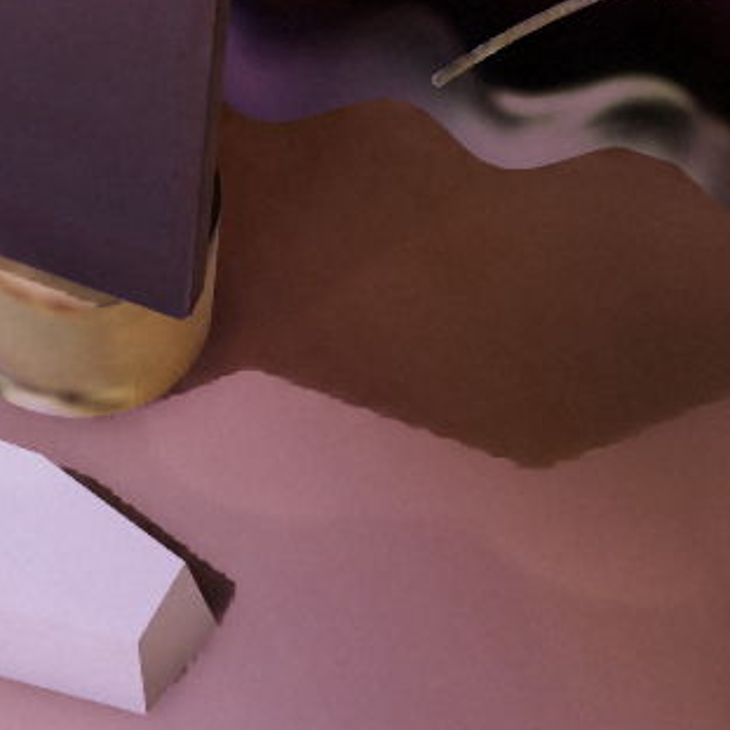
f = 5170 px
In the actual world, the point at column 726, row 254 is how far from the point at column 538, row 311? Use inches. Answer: 1.9
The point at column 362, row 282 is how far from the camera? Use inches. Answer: 47.1
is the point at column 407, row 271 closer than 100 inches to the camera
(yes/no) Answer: Yes
